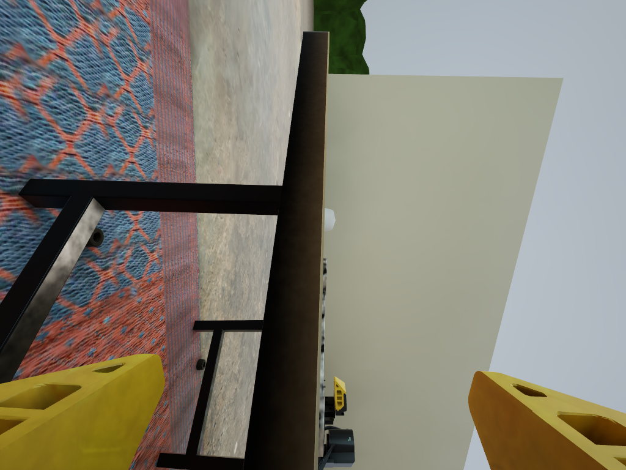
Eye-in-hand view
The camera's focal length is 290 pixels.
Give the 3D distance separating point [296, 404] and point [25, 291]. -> 25.1 centimeters.
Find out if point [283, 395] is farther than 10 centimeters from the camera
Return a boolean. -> False
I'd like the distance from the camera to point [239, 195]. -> 26.8 centimeters.
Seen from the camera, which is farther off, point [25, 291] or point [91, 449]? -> Point [25, 291].
